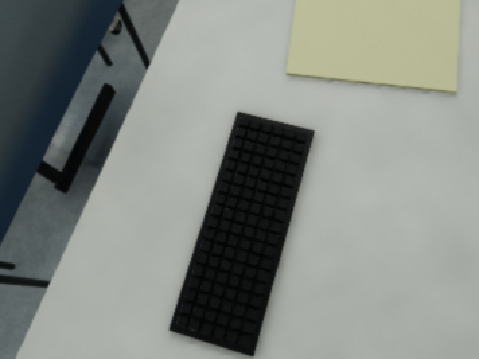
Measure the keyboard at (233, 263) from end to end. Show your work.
Physical size ≈ 35.7 cm
Edges: (210, 344), (274, 121)
Size in pixels = √((274 - 210)² + (344 - 121)²) = 232 px
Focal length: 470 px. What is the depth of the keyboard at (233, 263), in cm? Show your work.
Depth = focal length · physical size / size in pixels = 470 · 35.7 / 232 = 72.3 cm
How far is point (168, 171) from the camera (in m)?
0.760
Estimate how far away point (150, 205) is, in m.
0.747
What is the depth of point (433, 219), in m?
0.719
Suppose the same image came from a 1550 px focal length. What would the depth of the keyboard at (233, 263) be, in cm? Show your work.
Depth = focal length · physical size / size in pixels = 1550 · 35.7 / 232 = 238.5 cm
